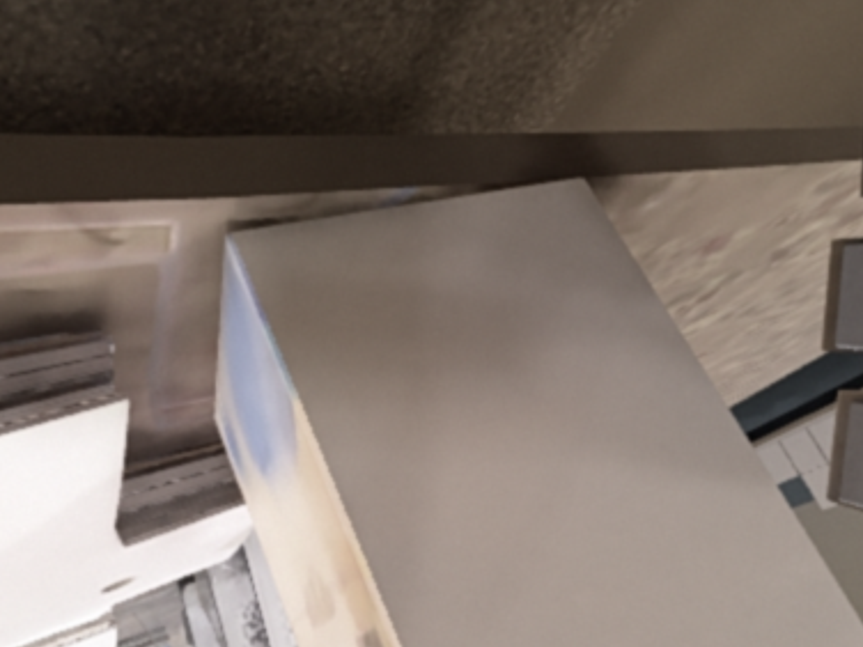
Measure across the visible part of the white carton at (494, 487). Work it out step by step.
Physical span ≈ 14.0 cm
Edge pixels: (287, 618), (698, 360)
Apparent span = sqrt((698 - 287)^2 + (618 - 360)^2) = 485 px
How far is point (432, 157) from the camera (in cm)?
19.5
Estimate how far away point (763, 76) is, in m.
1.637
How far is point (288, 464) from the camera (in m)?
0.175
